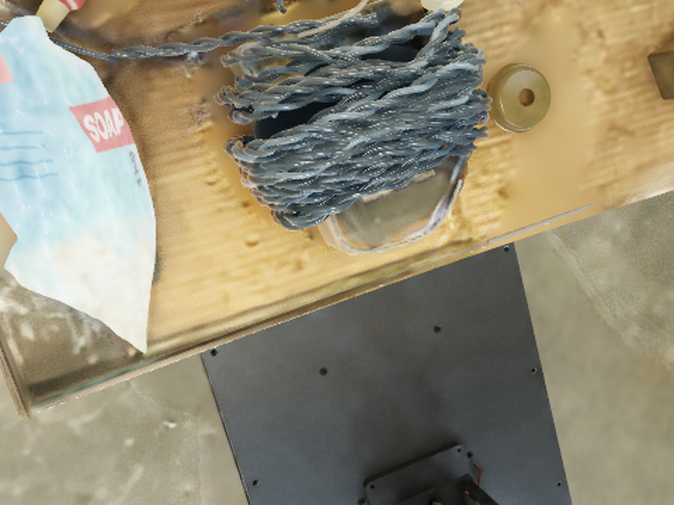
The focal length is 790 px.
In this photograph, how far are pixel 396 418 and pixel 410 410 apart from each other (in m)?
0.025

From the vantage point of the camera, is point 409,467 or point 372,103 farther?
point 409,467

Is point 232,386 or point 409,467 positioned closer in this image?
point 232,386

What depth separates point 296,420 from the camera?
1.154m

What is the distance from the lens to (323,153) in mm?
382

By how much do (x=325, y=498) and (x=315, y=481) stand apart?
0.033 meters

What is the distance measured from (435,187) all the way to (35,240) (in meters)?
0.208

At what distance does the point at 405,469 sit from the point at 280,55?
932 millimetres

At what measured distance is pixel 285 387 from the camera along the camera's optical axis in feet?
3.748

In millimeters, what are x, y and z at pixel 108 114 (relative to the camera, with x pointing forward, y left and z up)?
(401, 115, 70)

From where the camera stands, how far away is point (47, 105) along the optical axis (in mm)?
380

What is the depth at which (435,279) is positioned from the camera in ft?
3.899

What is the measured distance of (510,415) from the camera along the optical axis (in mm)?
1260

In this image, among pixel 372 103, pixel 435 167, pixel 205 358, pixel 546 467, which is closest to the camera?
pixel 372 103

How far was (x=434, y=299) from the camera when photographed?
3.912ft

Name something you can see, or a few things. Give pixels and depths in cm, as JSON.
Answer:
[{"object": "blue twisted cord", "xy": [361, 146], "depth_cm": 38.6}, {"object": "round disc", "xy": [521, 115], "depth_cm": 48.5}, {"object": "light blue soap packet", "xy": [84, 170], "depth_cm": 37.6}]

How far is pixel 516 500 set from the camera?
1.285 meters

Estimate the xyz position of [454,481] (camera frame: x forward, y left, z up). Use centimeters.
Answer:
(118.7, -17.7, -34.7)
